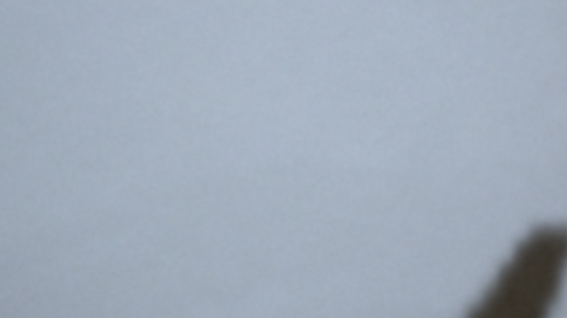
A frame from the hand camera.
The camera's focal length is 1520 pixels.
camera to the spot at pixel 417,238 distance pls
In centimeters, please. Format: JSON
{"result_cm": 15.6}

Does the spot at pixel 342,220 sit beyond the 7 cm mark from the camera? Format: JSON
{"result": true}

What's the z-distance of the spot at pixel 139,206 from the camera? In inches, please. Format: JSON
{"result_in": 5.5}

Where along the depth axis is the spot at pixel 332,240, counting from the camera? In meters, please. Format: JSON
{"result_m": 0.152}

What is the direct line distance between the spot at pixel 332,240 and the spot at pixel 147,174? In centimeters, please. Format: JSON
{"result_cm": 2.5}

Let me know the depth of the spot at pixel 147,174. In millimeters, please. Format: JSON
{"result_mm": 135}

